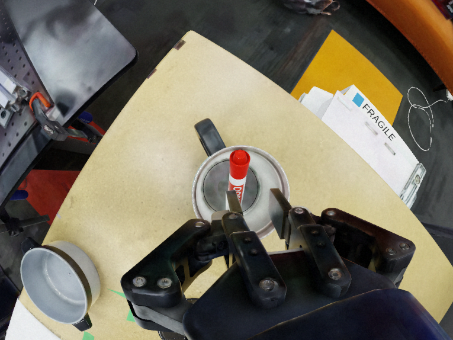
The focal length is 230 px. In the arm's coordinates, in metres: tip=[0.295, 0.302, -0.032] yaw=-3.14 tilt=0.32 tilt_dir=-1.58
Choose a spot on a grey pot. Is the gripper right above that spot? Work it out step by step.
Grey pot: at (74, 286)
Going straight down, the gripper lands at: (240, 192)
Offset right in the picture ≈ -0.259 m
Offset up in the picture ≈ -0.160 m
Picture right, in the arm's axes = (cos(yaw), sin(yaw)) = (cos(-3.14), sin(-3.14)) = (-1.000, -0.002)
Picture up, in the arm's axes = (-sin(yaw), cos(yaw)) = (0.002, -1.000)
Move = offset right × picture right + offset up × picture up = -0.259 × (-1.000, -0.002) + (-0.160) × (0.002, -1.000) = (0.259, 0.161) m
Target = tip + move = (0.295, 0.302) + (0.259, 0.161) = (0.554, 0.463) m
Distance to move = √(0.259² + 0.161²) = 0.305 m
Lined up (within 0.02 m)? 0.305 ≥ 0.02, so no
